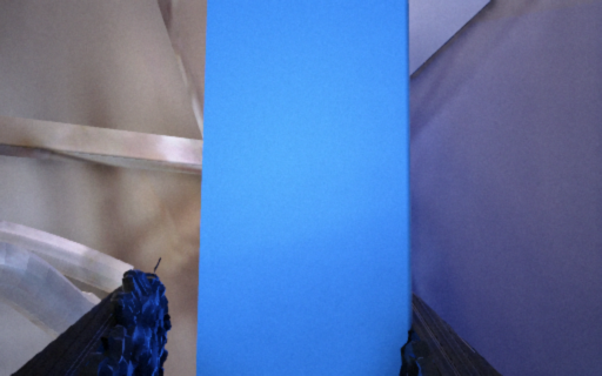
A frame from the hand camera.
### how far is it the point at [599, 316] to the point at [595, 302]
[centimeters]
0.5 cm

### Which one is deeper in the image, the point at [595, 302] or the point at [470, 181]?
the point at [470, 181]

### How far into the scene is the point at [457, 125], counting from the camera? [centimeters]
32.2 cm

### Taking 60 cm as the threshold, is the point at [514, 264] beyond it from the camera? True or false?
false

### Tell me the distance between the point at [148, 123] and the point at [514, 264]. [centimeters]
43.8 cm

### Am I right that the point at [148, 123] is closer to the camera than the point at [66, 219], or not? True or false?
false

